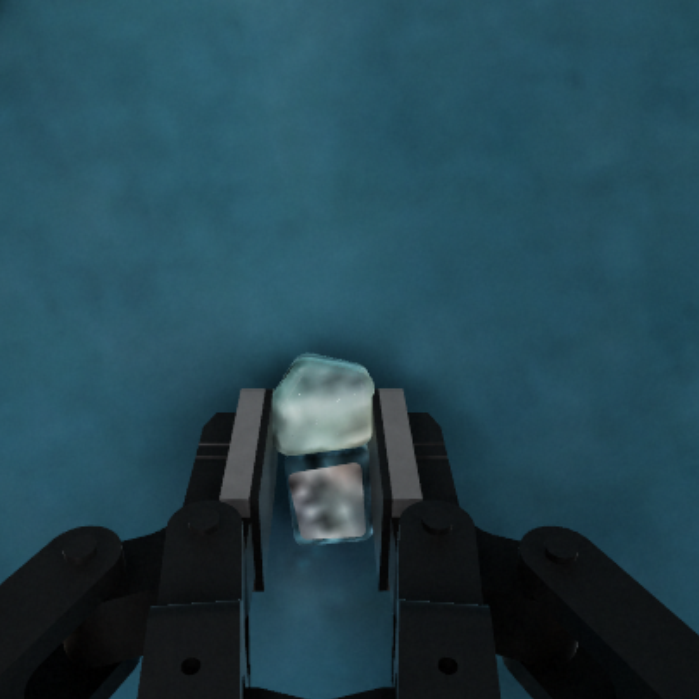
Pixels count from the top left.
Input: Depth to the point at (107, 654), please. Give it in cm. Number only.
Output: 12
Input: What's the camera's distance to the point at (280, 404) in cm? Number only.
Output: 15
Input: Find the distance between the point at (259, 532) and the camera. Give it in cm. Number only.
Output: 13
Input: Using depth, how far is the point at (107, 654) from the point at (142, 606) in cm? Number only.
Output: 1
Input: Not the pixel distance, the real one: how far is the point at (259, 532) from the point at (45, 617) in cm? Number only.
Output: 4
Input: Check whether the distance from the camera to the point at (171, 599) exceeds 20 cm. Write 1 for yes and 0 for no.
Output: 0
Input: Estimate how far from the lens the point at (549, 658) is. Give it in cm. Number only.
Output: 12
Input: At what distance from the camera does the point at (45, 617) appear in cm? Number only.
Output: 10
